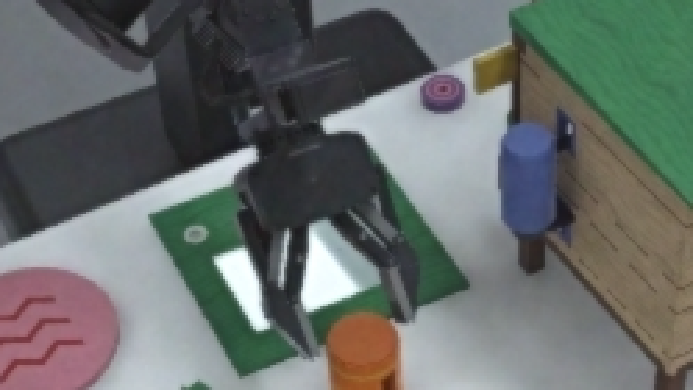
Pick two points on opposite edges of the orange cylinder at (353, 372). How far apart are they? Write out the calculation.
True size ≈ 4.7 cm
Edge pixels: (328, 374), (400, 369)
Size in the image = √((400 − 328)² + (374 − 369)²) = 72 px
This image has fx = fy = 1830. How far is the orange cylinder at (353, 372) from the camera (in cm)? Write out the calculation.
Depth = focal length × true size / size in the image = 1830 × 4.7 / 72 = 119.5 cm
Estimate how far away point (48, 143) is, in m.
2.262
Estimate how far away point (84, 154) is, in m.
2.243
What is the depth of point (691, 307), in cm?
110.0
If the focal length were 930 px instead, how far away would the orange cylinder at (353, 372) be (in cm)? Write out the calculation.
Depth = focal length × true size / size in the image = 930 × 4.7 / 72 = 60.7 cm
